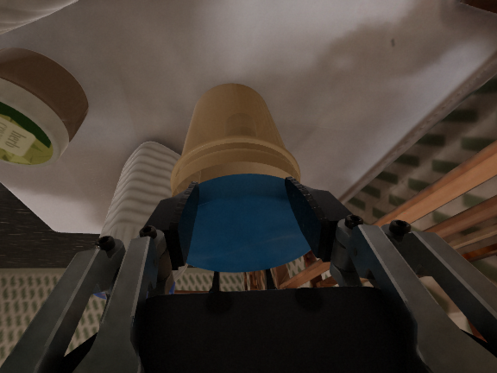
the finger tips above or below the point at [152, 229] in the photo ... Above.
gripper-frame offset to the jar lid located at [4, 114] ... 205 mm to the left, then 40 mm up, then 71 mm forward.
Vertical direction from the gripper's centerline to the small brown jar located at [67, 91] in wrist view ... Up.
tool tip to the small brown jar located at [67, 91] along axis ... 126 mm.
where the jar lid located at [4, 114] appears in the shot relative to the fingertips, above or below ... Above.
